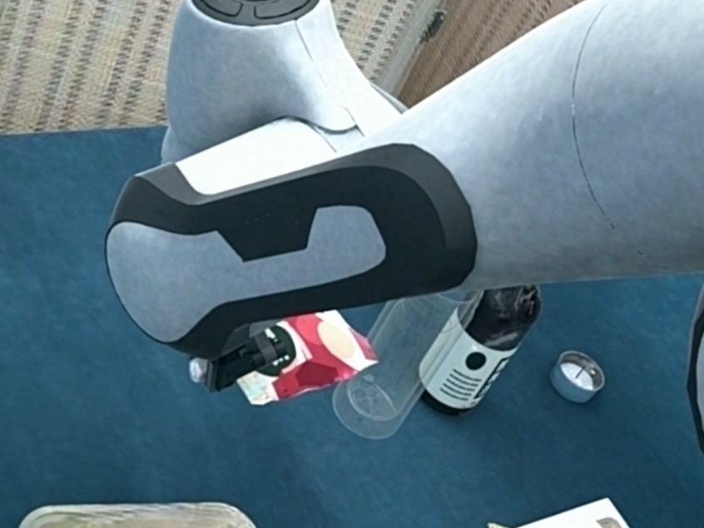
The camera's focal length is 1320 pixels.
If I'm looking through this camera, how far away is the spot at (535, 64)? 474 millimeters
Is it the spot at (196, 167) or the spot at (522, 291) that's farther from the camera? the spot at (522, 291)
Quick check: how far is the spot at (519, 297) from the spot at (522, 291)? 6 millimeters
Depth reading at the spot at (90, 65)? 1513 millimeters
